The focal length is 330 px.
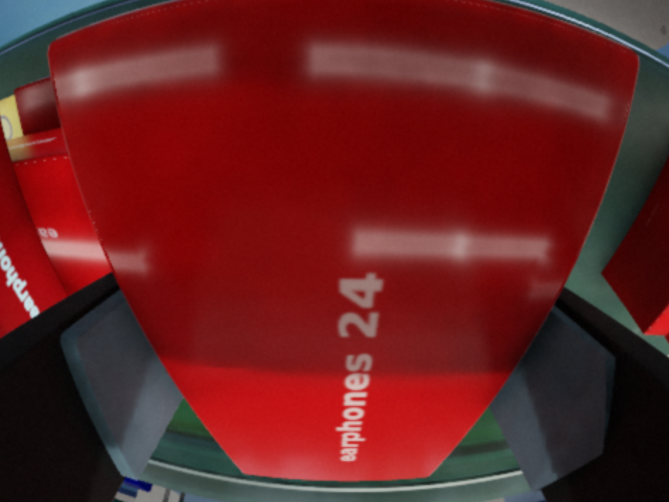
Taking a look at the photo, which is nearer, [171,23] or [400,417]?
[171,23]

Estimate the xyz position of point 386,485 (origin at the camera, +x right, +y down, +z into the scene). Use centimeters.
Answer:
(9.7, 44.7, 52.3)

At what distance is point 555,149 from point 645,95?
200 millimetres

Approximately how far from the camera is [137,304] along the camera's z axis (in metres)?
0.042

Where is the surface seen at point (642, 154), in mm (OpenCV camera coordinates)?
(194, -59, 141)

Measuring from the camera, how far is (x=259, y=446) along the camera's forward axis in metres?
0.073

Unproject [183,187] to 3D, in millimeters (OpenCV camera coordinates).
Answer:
(-15, -6, 31)

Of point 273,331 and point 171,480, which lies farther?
point 171,480

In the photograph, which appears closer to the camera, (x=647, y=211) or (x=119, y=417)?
(x=119, y=417)

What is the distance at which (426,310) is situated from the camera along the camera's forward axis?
0.041 m

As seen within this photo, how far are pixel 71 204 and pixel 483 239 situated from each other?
0.113m

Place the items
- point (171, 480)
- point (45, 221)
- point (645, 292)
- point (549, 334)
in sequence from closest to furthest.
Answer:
point (549, 334), point (45, 221), point (645, 292), point (171, 480)

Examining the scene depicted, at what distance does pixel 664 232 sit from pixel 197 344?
0.252m

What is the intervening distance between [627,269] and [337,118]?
9.84 inches

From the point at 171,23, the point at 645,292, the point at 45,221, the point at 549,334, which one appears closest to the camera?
the point at 171,23

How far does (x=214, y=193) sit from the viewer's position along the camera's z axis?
32 millimetres

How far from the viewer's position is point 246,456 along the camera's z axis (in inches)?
3.12

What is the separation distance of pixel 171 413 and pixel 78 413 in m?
0.025

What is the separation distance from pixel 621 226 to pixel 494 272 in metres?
0.227

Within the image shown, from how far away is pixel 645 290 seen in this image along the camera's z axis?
0.151 m

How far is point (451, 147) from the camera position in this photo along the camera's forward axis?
0.028 metres

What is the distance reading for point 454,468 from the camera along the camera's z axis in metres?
0.479

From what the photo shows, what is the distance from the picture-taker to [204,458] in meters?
0.479
